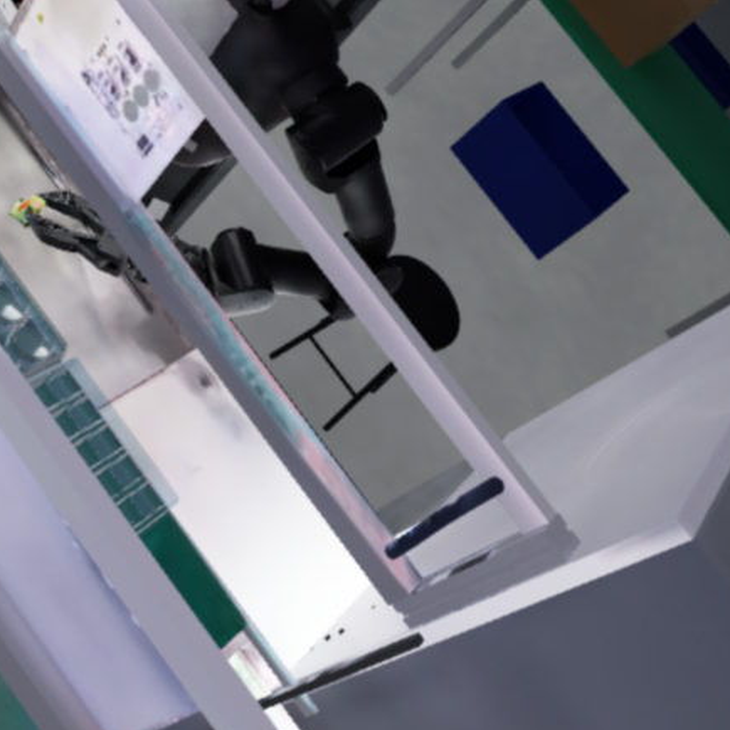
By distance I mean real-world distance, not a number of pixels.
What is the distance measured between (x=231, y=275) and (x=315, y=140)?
0.802 ft

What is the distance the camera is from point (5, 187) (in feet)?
6.010

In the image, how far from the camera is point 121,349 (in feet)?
6.007

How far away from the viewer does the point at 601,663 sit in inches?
44.07

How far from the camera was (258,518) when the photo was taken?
5.930ft

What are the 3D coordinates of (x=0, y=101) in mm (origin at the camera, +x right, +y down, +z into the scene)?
(-731, -528, 1919)

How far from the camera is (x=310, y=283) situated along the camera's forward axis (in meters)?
1.627

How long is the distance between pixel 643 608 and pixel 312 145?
2.511 ft

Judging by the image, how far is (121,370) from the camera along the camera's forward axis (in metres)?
1.808

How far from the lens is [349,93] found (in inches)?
57.18

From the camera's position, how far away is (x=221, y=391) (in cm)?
189.0

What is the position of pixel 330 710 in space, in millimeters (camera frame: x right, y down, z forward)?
(-51, 478, 1413)

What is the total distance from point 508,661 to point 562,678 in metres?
0.065

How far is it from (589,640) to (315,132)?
2.541 ft

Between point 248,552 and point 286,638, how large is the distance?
158 mm

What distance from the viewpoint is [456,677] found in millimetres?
1249

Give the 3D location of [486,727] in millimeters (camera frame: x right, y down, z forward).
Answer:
(145, 440, 1257)

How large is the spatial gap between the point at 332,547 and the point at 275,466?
18.4 centimetres
